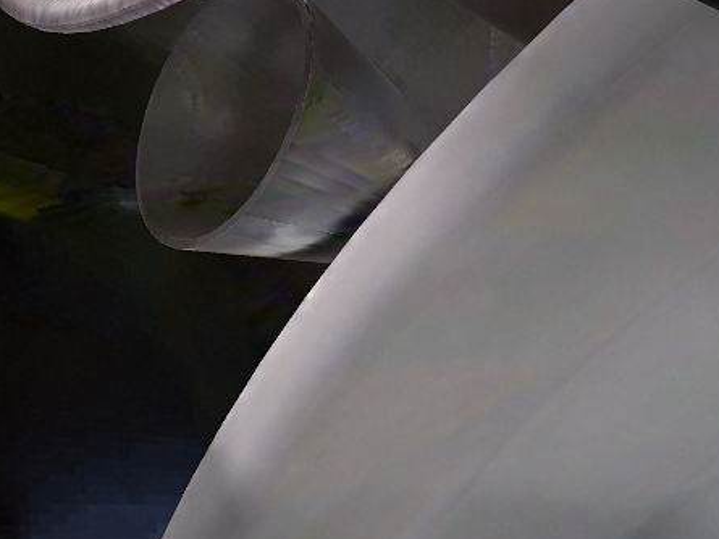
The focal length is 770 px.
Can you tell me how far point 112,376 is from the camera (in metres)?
0.248

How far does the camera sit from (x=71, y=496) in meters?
0.212

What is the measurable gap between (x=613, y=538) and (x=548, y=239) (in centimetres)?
5.3

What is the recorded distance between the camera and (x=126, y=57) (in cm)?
29.7

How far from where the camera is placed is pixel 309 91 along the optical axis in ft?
0.692

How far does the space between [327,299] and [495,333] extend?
18 millimetres

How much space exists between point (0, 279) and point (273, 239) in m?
0.092

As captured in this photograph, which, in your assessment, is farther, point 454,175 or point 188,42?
point 188,42

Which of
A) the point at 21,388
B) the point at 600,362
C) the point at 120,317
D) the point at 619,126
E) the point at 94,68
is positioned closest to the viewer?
the point at 619,126

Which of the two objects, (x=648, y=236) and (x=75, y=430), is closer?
(x=648, y=236)

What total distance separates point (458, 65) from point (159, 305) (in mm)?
151

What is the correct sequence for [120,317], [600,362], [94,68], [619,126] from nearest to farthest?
1. [619,126]
2. [600,362]
3. [120,317]
4. [94,68]

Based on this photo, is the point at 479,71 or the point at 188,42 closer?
the point at 188,42

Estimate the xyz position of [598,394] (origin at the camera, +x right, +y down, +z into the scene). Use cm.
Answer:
(2.8, 1.5, 9.2)

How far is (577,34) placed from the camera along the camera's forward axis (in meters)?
0.066

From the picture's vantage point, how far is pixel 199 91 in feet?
0.921

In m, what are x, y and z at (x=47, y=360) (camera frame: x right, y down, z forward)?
(-0.099, 0.029, 0.235)

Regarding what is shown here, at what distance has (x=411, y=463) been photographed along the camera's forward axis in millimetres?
88

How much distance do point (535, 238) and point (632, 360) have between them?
2.6 cm

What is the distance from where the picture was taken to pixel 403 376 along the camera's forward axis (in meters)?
0.080

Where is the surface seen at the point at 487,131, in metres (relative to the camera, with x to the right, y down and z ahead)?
(0.011, -0.012, 0.070)

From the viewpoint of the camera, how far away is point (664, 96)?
2.52 inches

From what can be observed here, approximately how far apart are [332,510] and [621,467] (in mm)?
39
